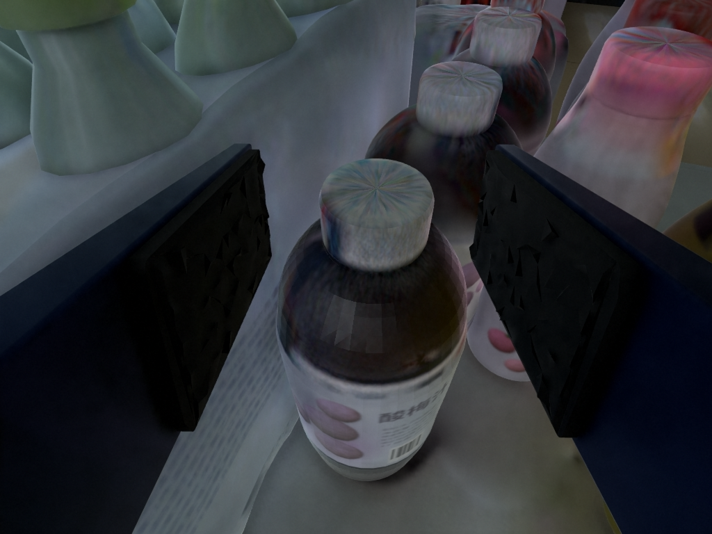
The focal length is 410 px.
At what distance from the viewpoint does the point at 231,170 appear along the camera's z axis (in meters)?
0.069

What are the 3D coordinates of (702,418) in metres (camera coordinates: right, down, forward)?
(0.028, 0.012, 0.032)

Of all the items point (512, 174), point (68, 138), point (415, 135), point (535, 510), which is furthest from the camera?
point (535, 510)

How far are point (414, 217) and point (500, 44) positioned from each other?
140 millimetres

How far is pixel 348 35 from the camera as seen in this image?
165 mm

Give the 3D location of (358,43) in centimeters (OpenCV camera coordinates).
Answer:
(0.1, -9.5, 17.2)

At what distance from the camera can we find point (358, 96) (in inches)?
7.28

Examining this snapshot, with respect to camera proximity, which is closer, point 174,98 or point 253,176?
point 253,176

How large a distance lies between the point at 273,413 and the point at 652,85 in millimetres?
195

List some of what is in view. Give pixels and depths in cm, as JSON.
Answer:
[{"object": "dark brown drink bottle", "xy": [379, 336], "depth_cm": 11.6}]

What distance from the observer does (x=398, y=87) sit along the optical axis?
24.1 cm

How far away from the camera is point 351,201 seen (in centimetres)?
10.7

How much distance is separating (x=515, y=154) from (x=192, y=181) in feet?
0.187

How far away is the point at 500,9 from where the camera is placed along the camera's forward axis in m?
0.203

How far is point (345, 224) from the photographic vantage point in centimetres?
10.3

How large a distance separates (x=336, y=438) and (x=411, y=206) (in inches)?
4.16

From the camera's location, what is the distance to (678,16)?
165 mm

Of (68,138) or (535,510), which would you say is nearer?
(68,138)
